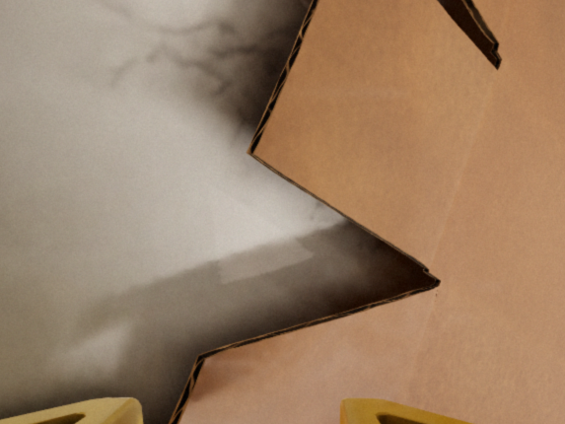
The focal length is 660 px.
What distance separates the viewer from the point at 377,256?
14.1cm

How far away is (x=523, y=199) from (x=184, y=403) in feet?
0.31

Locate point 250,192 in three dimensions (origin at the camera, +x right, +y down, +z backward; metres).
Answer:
(-0.005, -0.003, -0.112)

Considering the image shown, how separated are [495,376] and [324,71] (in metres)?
0.09

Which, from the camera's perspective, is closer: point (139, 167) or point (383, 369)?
point (139, 167)

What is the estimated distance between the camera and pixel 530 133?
0.15m

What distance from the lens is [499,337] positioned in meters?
0.15

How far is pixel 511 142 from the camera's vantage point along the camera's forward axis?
5.56 inches

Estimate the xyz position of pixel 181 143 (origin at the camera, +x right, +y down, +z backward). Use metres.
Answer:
(-0.015, -0.010, -0.101)

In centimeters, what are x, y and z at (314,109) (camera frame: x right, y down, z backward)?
(0.5, -1.6, -10.0)

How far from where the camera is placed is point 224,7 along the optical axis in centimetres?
10.3

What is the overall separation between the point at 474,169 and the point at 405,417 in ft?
0.23

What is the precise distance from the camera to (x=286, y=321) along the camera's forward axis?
0.402ft

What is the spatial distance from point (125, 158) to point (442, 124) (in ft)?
0.20

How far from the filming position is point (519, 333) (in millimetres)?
159

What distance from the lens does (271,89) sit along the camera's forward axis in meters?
0.11

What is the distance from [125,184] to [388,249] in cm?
6.8

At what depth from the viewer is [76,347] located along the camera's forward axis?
0.303 ft

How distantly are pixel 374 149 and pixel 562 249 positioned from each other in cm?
8.6
